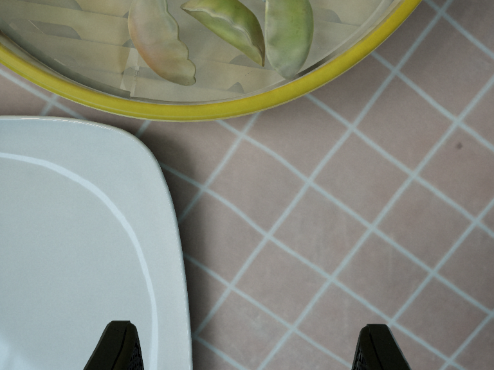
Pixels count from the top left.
Question: How far must I translate sideways so my jaws align with the green dumpling @ <222, 12>? Tell me briefly.
Answer: 10mm to the left, approximately.

Question: How much approach distance remains between the fingertips and the yellow rimmed bamboo steamer basket @ <326, 75>? Tell me briefly.
Answer: Approx. 133mm.

Question: How far is the fingertip position from the surface at <377, 281>? Tell me briefly.
Answer: approx 218mm

Question: So is the yellow rimmed bamboo steamer basket @ <326, 75> left of the fingers, or right of them? Tell me briefly.
Answer: From what I can see, right.

